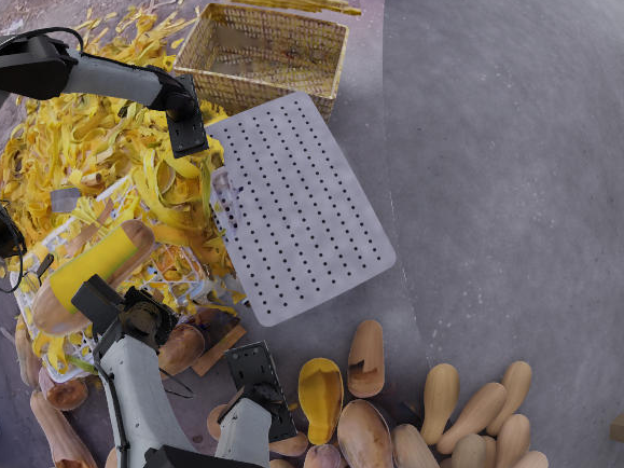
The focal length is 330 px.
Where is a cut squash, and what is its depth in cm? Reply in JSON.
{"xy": [69, 453], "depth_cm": 62.6}
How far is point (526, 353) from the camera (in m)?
0.82
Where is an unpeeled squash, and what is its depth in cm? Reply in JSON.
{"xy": [361, 439], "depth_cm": 64.9}
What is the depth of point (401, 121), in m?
1.11
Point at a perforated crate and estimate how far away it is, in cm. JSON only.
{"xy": [313, 256], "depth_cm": 68.9}
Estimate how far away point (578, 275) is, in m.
0.90
